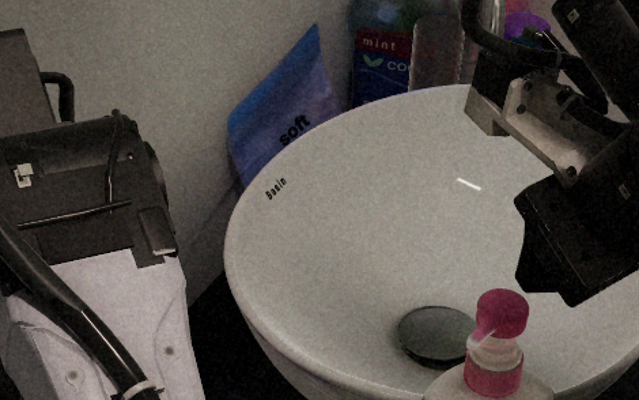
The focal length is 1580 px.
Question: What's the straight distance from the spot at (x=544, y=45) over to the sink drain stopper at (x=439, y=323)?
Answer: They're about 46.0 cm apart.

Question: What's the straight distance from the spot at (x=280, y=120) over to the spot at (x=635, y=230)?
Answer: They're about 56.5 cm apart.

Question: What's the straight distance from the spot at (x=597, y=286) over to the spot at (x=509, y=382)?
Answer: They're about 15.4 cm apart.

